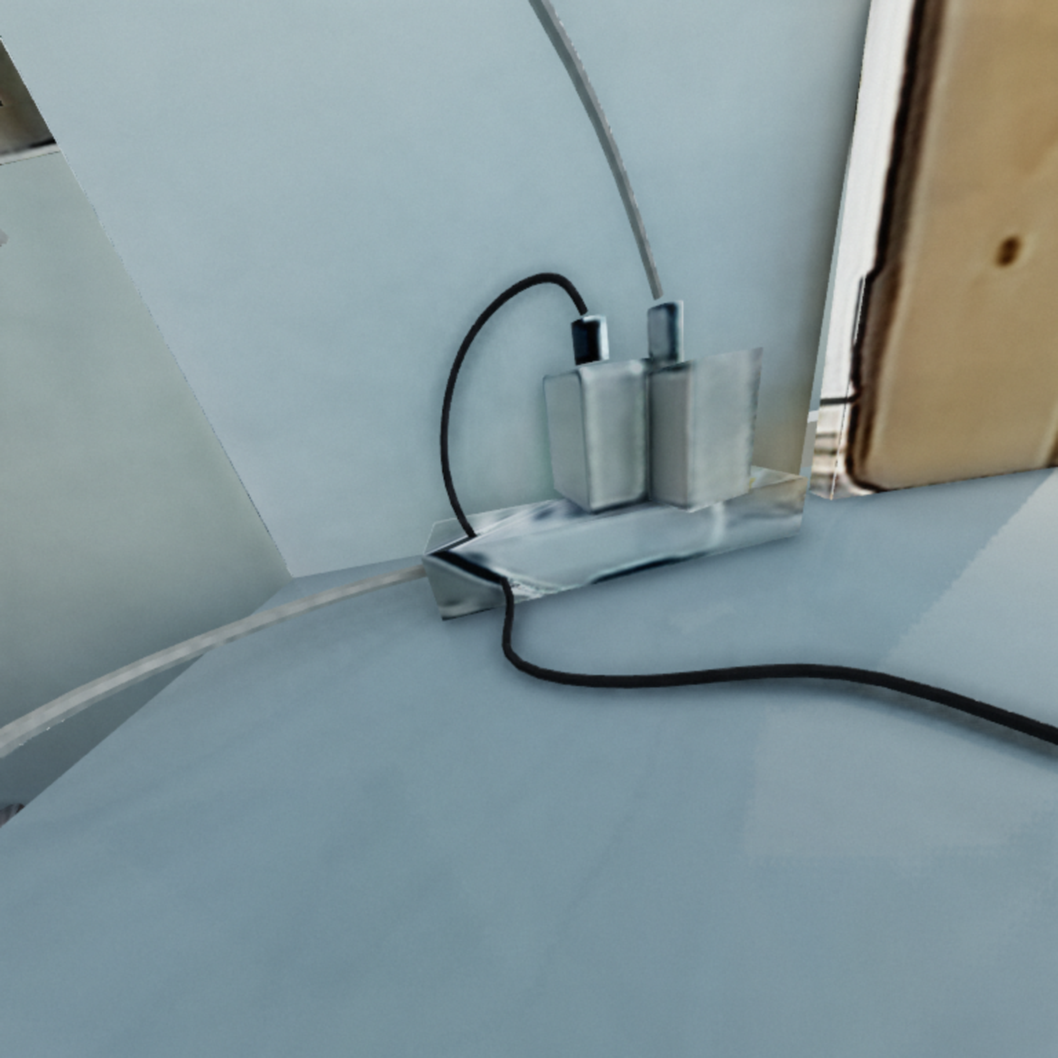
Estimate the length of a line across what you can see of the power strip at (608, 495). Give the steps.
Actual size ≈ 8.3 cm
Edge pixels: (577, 367), (628, 575)
Size in pixels = √((628 - 577)² + (575 - 367)²) = 214 px
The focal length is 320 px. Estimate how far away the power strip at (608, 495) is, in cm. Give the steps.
Distance from the camera = focal length × actual size / size in pixels = 320 × 8.3 / 214 = 12.4 cm
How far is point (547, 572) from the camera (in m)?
0.130
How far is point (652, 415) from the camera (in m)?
0.119
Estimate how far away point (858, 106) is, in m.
0.129
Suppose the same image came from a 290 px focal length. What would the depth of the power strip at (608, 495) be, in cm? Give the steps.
Distance from the camera = focal length × actual size / size in pixels = 290 × 8.3 / 214 = 11.2 cm
